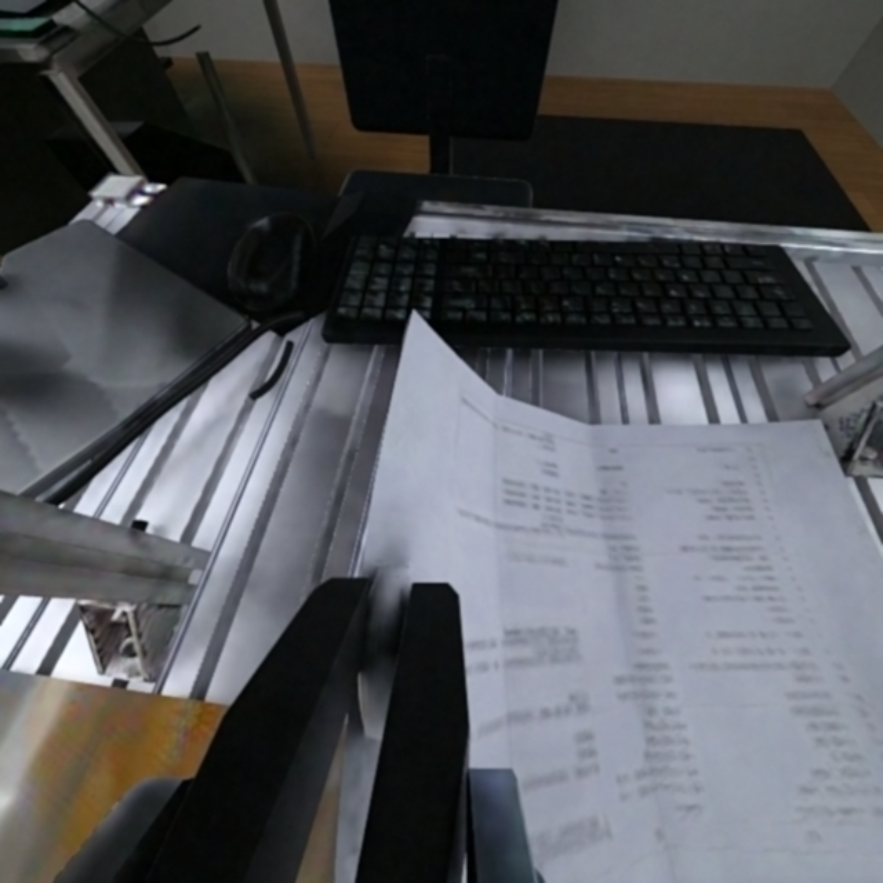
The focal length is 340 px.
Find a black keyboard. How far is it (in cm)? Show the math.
Pixel: (642, 275)
Opposite edges: (335, 288), (820, 301)
Size in the image = sqrt((820 - 335)^2 + (301 - 288)^2) = 485 px
Real size: about 37.1 cm
Depth = focal length * real size / size in the image = 340 * 37.1 / 485 = 26.0 cm
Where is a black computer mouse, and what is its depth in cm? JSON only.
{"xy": [290, 240], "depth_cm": 27.4}
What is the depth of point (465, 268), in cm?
27.7
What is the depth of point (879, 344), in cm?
26.5
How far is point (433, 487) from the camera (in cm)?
13.2
